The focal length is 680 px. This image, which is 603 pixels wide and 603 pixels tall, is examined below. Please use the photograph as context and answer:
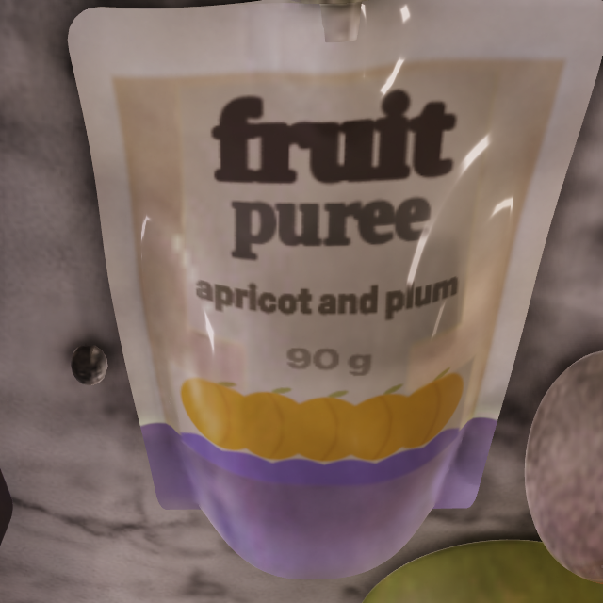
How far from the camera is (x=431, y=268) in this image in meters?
0.111

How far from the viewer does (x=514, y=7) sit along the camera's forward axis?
9.6 cm

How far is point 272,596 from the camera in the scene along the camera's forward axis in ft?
0.688

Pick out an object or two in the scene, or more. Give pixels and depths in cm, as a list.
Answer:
- packet (362,292): 11.0 cm
- small dark ball (89,363): 14.7 cm

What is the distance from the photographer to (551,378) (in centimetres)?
15.6

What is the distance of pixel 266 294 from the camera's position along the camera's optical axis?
11.0cm

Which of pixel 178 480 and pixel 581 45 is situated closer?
pixel 581 45

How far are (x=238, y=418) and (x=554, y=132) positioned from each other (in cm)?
7.2

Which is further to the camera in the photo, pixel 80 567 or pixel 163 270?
pixel 80 567

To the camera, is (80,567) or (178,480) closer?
(178,480)

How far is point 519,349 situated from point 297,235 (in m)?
0.069

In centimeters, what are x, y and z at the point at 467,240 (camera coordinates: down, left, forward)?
(-1.0, -2.7, 11.2)

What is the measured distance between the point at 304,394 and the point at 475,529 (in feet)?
0.322

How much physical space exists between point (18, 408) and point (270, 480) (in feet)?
0.226

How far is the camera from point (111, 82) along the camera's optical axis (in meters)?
0.100

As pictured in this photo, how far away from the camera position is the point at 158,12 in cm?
9.6

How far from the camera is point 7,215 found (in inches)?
5.16

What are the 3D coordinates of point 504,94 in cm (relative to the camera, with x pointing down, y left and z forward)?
(-3.1, -3.0, 10.2)
